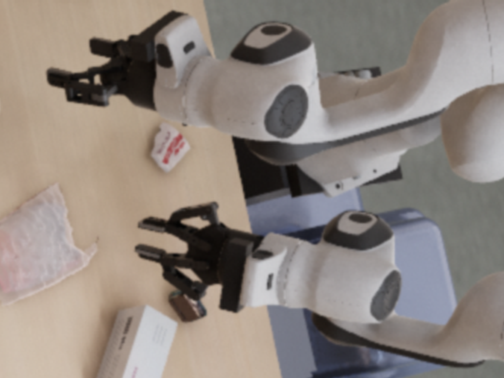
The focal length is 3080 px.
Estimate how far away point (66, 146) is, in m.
4.207
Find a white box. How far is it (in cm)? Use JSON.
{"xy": [144, 340], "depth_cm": 415.8}
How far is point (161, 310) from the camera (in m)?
4.264
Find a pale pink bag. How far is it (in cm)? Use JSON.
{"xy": [11, 251], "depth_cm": 410.2}
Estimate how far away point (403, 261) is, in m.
4.513
